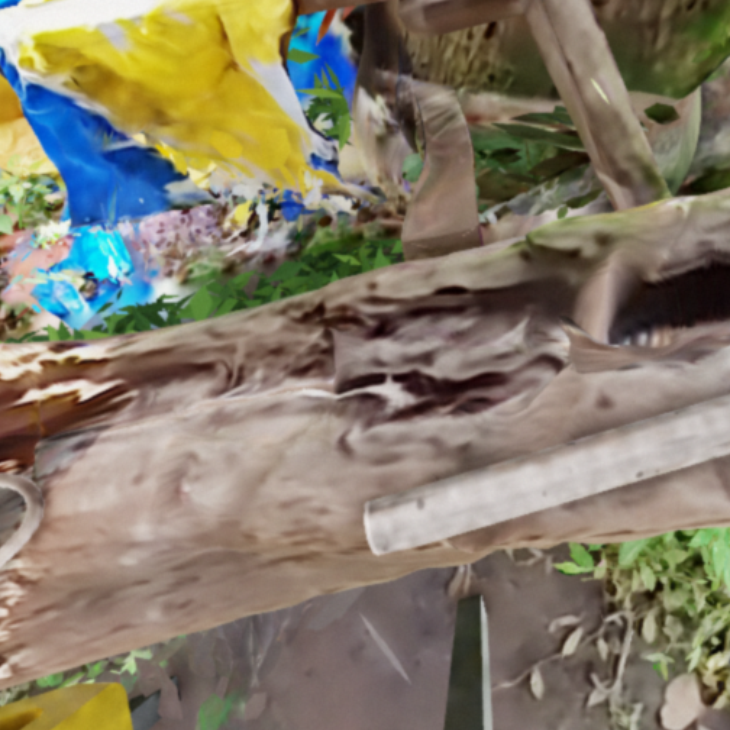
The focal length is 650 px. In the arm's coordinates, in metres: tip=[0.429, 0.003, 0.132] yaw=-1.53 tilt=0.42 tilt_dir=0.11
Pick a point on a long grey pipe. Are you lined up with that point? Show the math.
Long grey pipe: pixel (562, 467)
Going straight down, the gripper lands at: (476, 503)
Gap right in the picture ≈ 0.042 m
Gap up in the picture ≈ 0.016 m
Picture right, in the arm's axes = (cos(yaw), sin(yaw)) = (cos(-1.53), sin(-1.53)) = (0.041, -0.999)
Picture up, in the arm's axes = (-sin(yaw), cos(yaw)) = (0.999, 0.041)
Move = gap right * picture right + gap up * picture up = 0.042 * (0.041, -0.999) + 0.016 * (0.999, 0.041) = (0.018, -0.041) m
Goal = tip + move = (0.429, 0.003) + (0.018, -0.041) = (0.447, -0.038) m
Distance to move = sqrt(0.018^2 + (-0.041)^2) = 0.045 m
Lined up (within 0.02 m)? 0.045 >= 0.02, so no
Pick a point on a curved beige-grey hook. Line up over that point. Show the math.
Curved beige-grey hook: pixel (31, 497)
Going straight down, the gripper lands at: (476, 503)
Gap right in the picture ≈ -0.240 m
Gap up in the picture ≈ 0.002 m
Picture right, in the arm's axes = (cos(yaw), sin(yaw)) = (cos(-1.53), sin(-1.53)) = (0.041, -0.999)
Picture up, in the arm's axes = (-sin(yaw), cos(yaw)) = (0.999, 0.041)
Move = gap right * picture right + gap up * picture up = -0.240 * (0.041, -0.999) + 0.002 * (0.999, 0.041) = (-0.008, 0.240) m
Goal = tip + move = (0.429, 0.003) + (-0.008, 0.240) = (0.421, 0.243) m
Distance to move = sqrt((-0.008)^2 + 0.240^2) = 0.240 m
Lined up before moving (within 0.02 m)? 0.240 >= 0.02, so no
